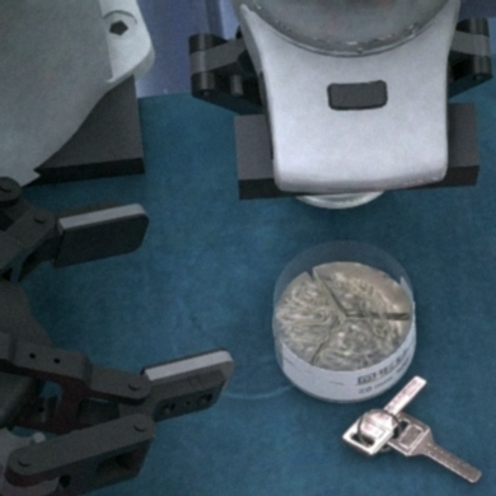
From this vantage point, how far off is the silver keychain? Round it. 1.10 metres or so.
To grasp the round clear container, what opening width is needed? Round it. Close to 0.06 metres.
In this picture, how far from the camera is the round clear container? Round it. About 1.10 metres.
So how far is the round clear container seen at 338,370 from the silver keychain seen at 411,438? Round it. Around 0.04 metres.
